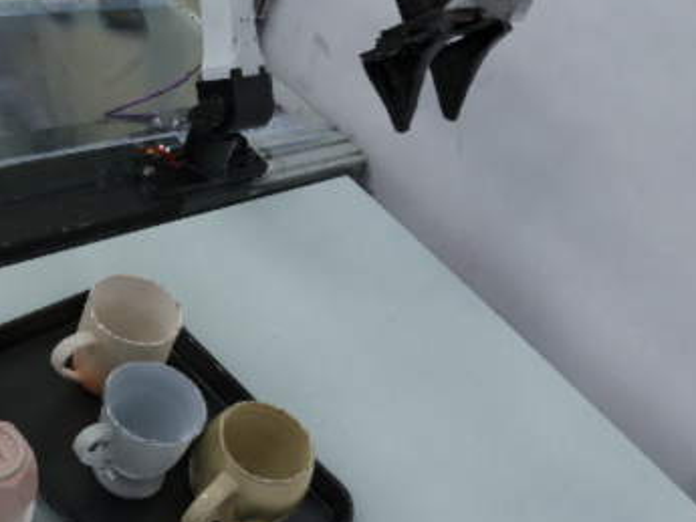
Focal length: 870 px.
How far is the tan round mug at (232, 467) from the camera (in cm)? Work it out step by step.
True size ≈ 10.1 cm
Edge pixels: (190, 462), (310, 478)
Apparent size = √((310 - 190)² + (478 - 462)²) = 121 px
Depth = focal length × true size / apparent size = 870 × 10.1 / 121 = 72.6 cm
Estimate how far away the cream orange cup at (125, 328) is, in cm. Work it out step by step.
True size ≈ 11.7 cm
Edge pixels: (88, 390), (154, 282)
Apparent size = √((154 - 88)² + (390 - 282)²) = 127 px
Depth = focal length × true size / apparent size = 870 × 11.7 / 127 = 80.1 cm
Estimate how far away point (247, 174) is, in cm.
113.7
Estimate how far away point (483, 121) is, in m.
1.169
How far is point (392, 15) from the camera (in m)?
1.238
